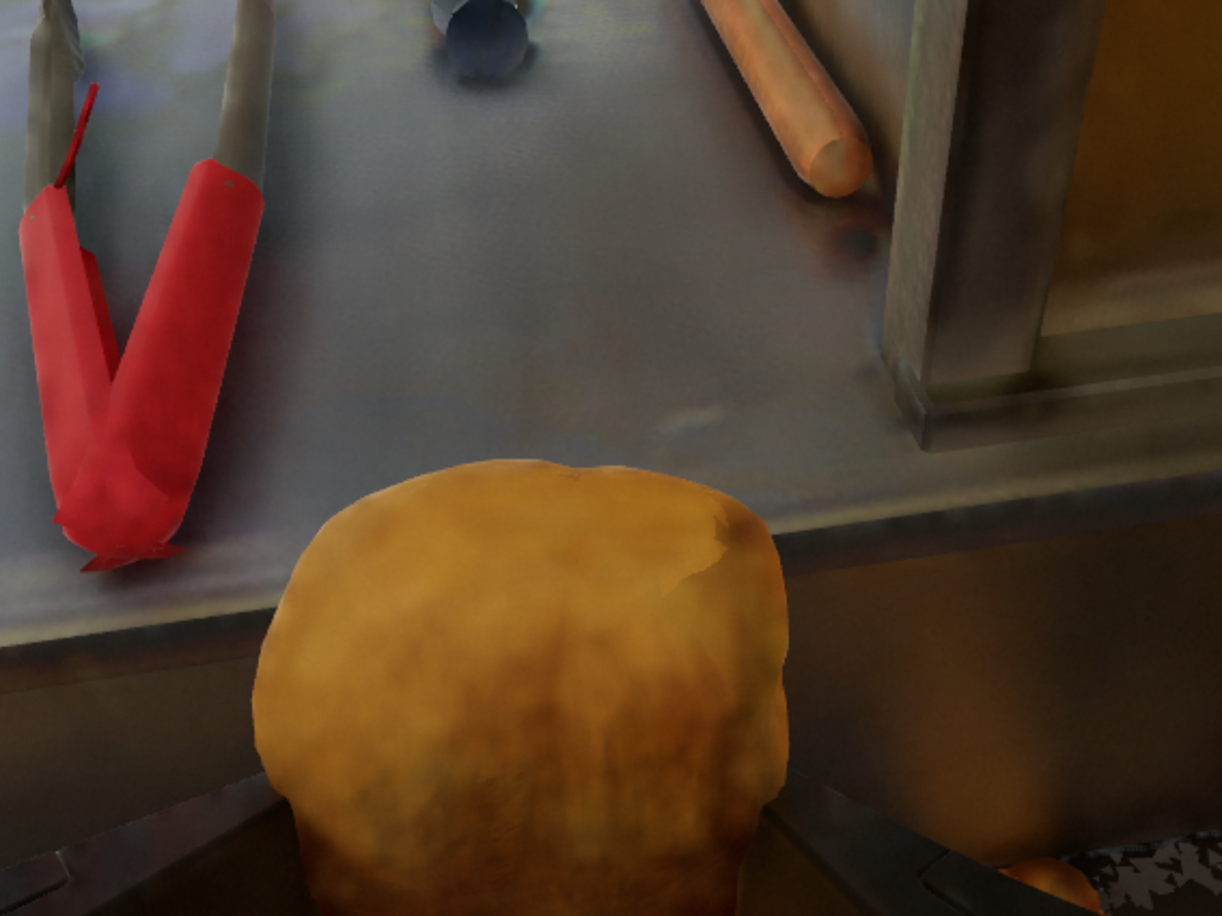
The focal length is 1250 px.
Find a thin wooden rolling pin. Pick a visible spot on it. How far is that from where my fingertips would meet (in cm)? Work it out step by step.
Where the fingertips would meet: at (540, 790), depth: about 12.6 cm
Thin wooden rolling pin: at (776, 72), depth: about 33.9 cm
Forward = object depth - fingertip depth = 33.9 - 12.6 = 21.3 cm
Right of the fingertips: about 5.1 cm
Down from the fingertips: about -14.8 cm
Straight-line distance = sqrt(forward^2 + right^2 + down^2) = sqrt(21.3^2 + 5.1^2 + (-14.8)^2) = 26.4 cm
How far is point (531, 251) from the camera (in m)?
0.312
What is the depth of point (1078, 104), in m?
0.209
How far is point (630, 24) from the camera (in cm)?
41.9
